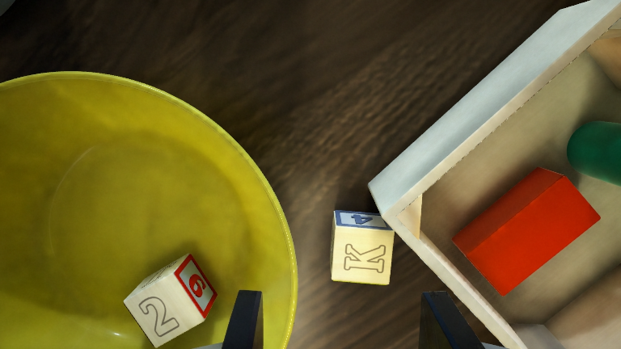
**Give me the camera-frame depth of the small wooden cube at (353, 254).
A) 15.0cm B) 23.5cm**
B

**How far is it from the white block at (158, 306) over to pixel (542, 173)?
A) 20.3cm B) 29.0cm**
A

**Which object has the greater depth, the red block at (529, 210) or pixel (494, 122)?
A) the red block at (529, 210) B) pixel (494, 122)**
A

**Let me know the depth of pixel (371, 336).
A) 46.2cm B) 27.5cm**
B

